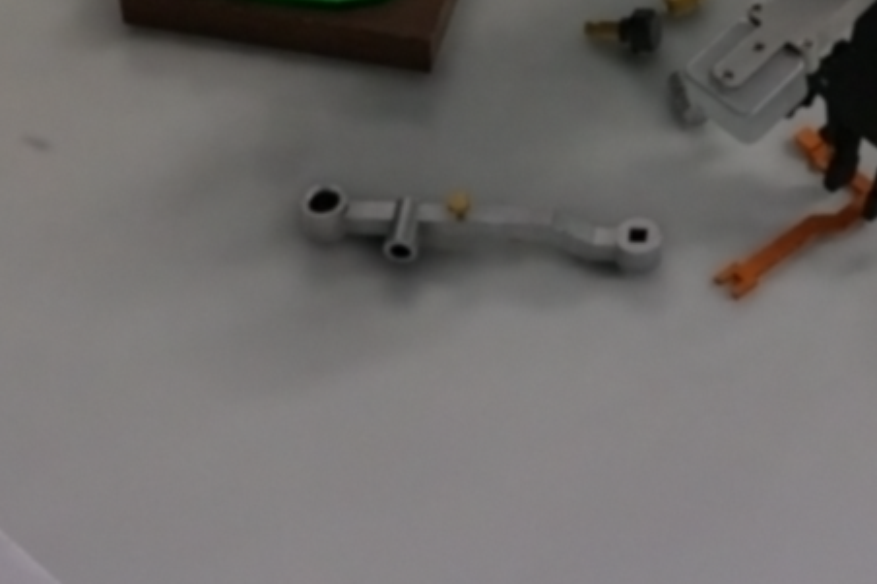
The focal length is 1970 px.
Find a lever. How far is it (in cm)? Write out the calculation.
Pixel: (323, 202)
Edges: (302, 218), (661, 245)
Size in pixels = √((661 - 302)² + (245 - 218)²) = 360 px
True size ≈ 18.2 cm
Distance = focal length × true size / size in pixels = 1970 × 18.2 / 360 = 99.6 cm
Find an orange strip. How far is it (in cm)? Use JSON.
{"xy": [746, 276], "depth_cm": 100.6}
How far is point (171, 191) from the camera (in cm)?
102.8
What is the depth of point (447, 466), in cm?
91.5
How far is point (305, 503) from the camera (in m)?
0.90
